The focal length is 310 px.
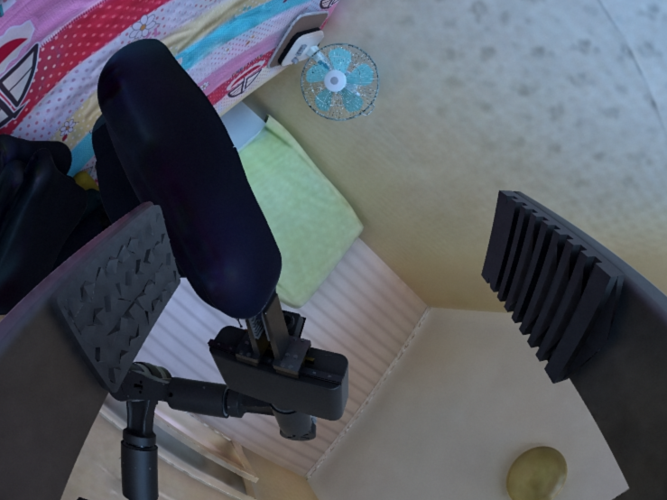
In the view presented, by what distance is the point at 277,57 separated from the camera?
1034 millimetres

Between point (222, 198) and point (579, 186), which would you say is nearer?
point (222, 198)

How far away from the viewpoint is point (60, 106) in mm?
361

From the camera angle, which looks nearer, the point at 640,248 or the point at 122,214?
the point at 122,214

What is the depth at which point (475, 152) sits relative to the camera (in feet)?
4.160

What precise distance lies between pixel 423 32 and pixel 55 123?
120.6cm

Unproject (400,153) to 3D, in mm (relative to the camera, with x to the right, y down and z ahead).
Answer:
(370, -532, 1614)

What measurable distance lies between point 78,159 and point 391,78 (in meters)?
1.257

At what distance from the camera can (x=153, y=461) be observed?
0.440m

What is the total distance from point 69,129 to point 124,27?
0.237 m

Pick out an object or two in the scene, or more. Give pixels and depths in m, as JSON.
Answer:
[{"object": "folded black garment", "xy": [154, 122], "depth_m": 0.153}, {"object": "folded black trousers", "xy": [10, 187], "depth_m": 0.267}]

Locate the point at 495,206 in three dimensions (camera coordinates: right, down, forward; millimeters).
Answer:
(846, -228, 1442)

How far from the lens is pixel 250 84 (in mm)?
1084

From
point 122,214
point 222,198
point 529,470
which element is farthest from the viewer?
point 529,470

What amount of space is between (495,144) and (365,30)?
2.488 feet

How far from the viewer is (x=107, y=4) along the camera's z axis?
27.8cm

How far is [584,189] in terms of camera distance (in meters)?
0.979

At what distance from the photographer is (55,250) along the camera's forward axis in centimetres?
45.3
